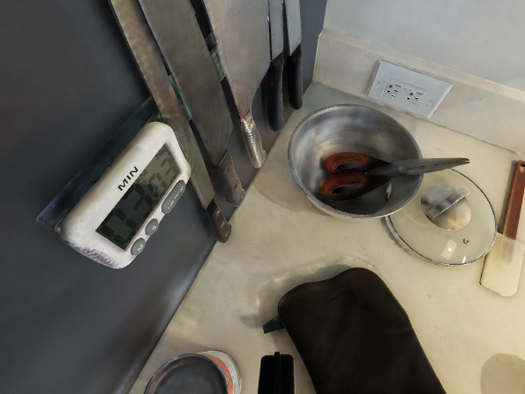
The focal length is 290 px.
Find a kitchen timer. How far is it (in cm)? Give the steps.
Location: (143, 187)
Opposite edges: (83, 255), (181, 146)
Size in pixels = √((181 - 83)² + (255 - 146)²) = 147 px
Physical size ≈ 8.4 cm
Depth = focal length × physical size / size in pixels = 290 × 8.4 / 147 = 16.6 cm
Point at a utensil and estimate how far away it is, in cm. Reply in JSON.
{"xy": [366, 179], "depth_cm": 43.8}
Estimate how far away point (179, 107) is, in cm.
20.3
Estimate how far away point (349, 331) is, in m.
0.346
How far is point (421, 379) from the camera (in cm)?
32.7
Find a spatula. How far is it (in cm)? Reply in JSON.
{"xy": [493, 273], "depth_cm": 42.2}
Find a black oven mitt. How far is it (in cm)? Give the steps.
Location: (359, 337)
Opposite edges: (309, 376), (412, 324)
Size in pixels = √((412 - 309)² + (376 - 324)²) = 115 px
Physical size ≈ 13.7 cm
Depth = focal length × physical size / size in pixels = 290 × 13.7 / 115 = 34.5 cm
